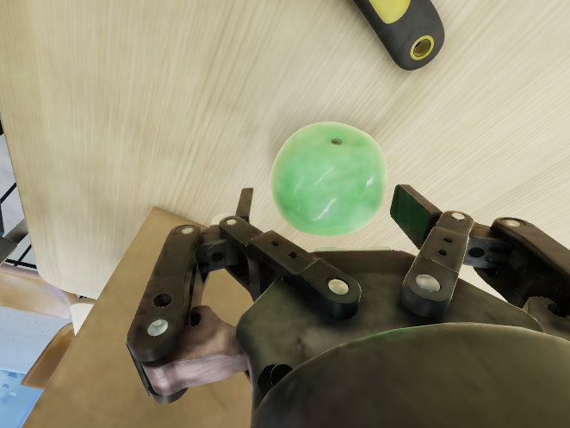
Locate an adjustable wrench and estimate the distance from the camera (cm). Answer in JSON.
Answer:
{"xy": [405, 21], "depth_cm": 13.4}

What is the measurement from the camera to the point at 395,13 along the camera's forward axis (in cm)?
13.1

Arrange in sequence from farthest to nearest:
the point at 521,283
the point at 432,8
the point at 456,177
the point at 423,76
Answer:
the point at 456,177
the point at 423,76
the point at 432,8
the point at 521,283

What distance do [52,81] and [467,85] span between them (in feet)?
0.93

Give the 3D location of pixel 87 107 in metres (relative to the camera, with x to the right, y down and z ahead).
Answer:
(-0.152, -0.082, 0.182)

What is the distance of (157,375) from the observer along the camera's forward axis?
6.5 cm

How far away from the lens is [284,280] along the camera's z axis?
8.9 cm

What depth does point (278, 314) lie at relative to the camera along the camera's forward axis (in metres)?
0.07

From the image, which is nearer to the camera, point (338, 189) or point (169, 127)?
point (338, 189)

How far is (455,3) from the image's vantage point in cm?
14.3

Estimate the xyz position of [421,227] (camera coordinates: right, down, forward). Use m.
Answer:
(0.068, 0.007, 0.132)

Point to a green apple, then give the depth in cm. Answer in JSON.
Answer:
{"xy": [325, 177], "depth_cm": 14.1}

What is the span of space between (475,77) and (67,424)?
1.051 feet

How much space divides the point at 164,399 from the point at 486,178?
266mm

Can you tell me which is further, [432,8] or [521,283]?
[432,8]

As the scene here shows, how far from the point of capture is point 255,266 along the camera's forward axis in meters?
0.10

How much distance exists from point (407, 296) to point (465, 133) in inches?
6.91

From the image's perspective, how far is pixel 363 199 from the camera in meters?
0.15

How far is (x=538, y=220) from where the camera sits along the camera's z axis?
25.7 cm
